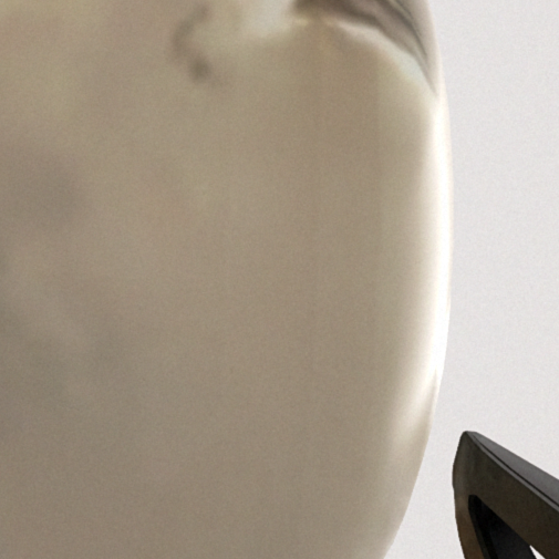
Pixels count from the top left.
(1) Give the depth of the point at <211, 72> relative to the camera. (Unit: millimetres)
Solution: 41 mm
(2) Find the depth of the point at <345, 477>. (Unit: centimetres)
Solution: 4.7 cm
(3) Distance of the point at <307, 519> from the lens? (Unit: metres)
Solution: 0.047 m
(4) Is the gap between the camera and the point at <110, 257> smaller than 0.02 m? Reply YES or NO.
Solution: NO
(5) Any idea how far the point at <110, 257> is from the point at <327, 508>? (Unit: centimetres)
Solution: 3.5 cm
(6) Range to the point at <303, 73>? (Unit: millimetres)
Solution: 43 mm
